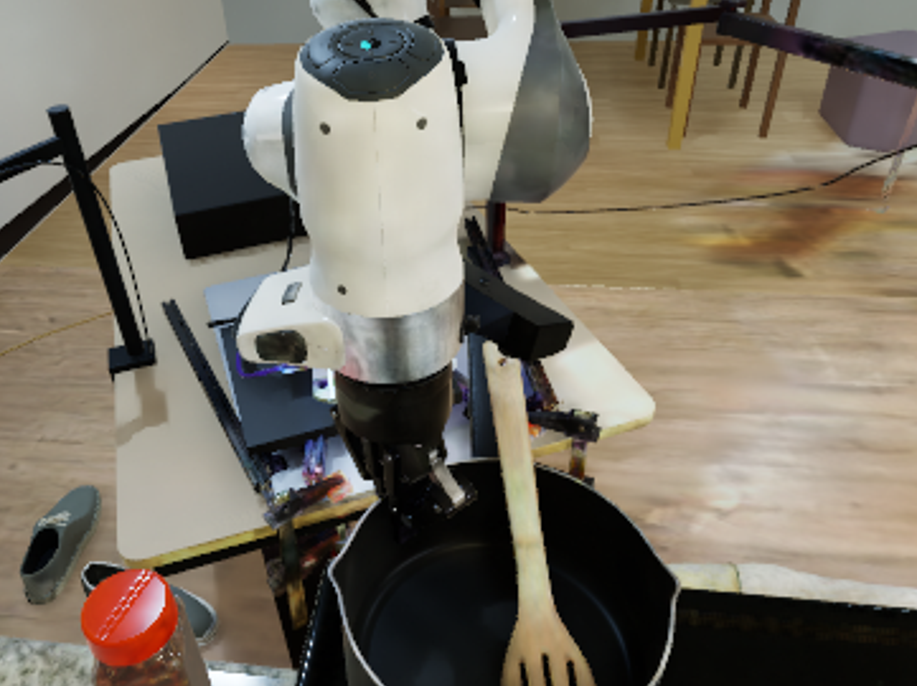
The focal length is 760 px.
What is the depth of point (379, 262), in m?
0.381
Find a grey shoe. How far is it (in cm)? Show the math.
Location: (49, 542)
Opposite edges: (27, 596), (88, 485)
Apparent size = sqrt((88 - 27)**2 + (596 - 485)**2) = 127 px
Physical size ~ 29.1 cm
Depth = focal length * physical size / apparent size = 760 * 29.1 / 127 = 174.1 cm
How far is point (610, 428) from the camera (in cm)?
93.1
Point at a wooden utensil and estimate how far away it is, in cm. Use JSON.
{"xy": [537, 611], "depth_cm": 49.3}
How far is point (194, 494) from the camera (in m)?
0.877
